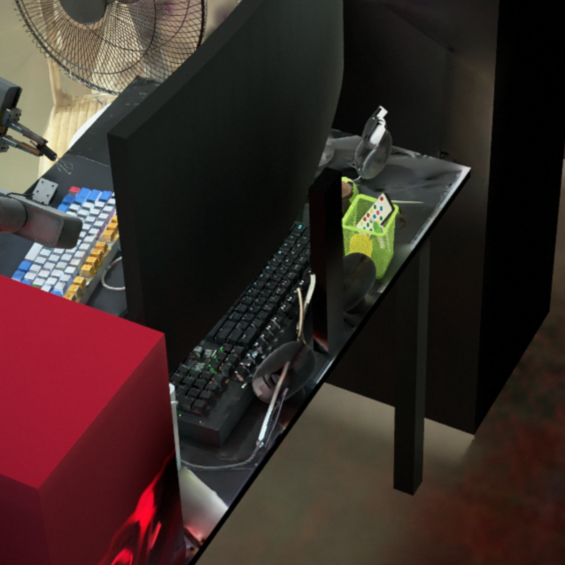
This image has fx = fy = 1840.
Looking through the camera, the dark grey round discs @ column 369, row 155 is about 2.9m away.
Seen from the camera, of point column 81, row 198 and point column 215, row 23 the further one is point column 215, row 23.
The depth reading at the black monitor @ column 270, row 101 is 2.4m.
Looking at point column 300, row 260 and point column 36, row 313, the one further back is point column 300, row 260.
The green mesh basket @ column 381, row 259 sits 2.8m from the camera.
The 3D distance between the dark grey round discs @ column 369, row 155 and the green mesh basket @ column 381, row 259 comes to 0.2m.
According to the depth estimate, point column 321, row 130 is 2.6m from the camera.
